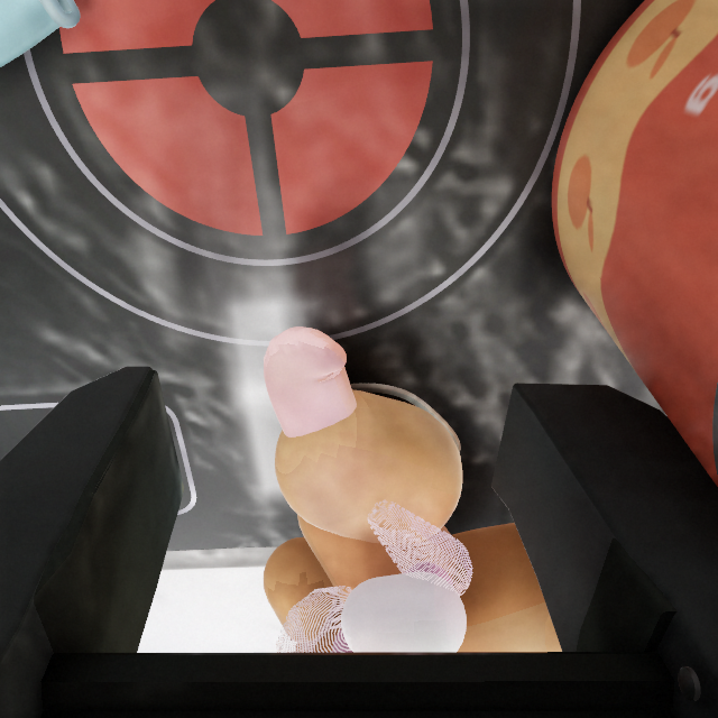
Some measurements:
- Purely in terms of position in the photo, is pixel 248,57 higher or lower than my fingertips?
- Higher.
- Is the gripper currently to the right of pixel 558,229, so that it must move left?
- No.
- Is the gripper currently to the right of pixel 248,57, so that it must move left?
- Yes.
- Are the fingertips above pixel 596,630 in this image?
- Yes.
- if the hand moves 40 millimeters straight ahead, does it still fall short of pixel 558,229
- No.
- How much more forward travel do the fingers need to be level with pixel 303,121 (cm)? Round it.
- 2 centimeters.
